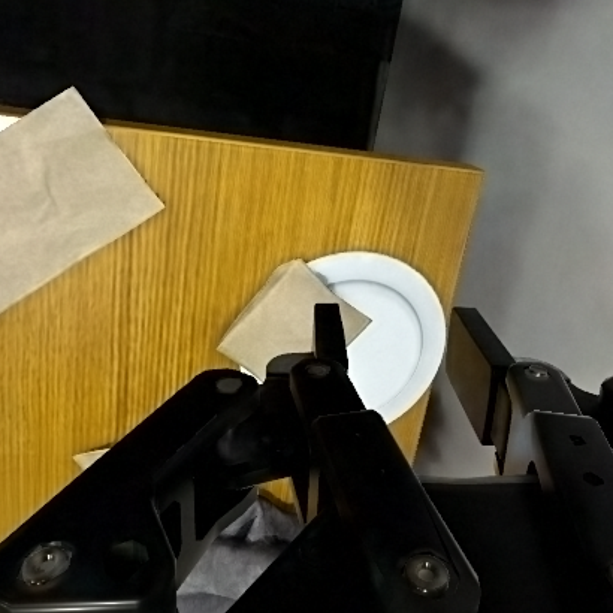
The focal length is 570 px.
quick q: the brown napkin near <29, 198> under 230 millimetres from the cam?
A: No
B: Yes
A
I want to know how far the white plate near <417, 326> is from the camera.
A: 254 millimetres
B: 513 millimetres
B
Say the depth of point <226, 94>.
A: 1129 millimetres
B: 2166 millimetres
A
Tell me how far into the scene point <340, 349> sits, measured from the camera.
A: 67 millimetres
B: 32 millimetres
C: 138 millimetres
C
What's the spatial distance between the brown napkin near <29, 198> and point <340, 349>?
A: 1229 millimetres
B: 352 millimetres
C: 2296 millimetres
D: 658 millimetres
B
